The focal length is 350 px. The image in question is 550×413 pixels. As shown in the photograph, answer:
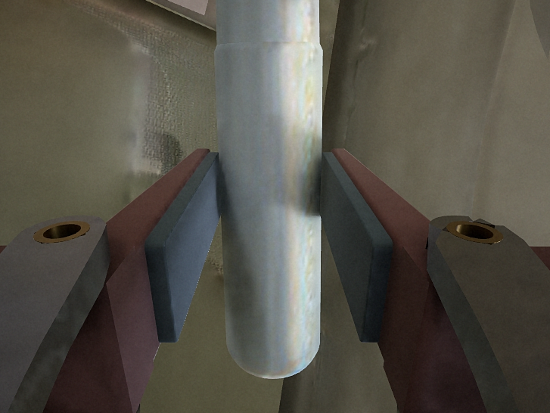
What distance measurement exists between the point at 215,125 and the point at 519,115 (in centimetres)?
15.5

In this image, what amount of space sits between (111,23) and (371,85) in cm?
17.9

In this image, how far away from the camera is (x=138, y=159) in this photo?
0.659 ft

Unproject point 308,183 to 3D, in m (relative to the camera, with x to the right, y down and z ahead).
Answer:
(0.010, -0.007, 0.101)

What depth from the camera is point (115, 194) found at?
197mm

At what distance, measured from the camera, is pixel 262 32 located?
84mm

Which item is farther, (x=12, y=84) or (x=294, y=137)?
(x=12, y=84)

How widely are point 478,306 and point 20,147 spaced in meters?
0.213

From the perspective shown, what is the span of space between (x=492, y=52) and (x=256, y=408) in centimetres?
25.3

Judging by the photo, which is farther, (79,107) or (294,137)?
(79,107)

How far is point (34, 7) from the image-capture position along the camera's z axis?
178 mm

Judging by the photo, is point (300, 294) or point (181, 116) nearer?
point (300, 294)

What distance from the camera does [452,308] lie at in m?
0.033

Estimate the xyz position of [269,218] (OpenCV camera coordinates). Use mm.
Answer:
(-2, 3, 100)

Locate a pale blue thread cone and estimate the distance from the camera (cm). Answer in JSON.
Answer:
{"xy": [260, 194], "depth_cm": 9.8}

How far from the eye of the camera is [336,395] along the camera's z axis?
245 mm

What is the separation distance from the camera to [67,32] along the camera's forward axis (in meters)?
0.185

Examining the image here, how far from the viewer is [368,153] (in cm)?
25.6
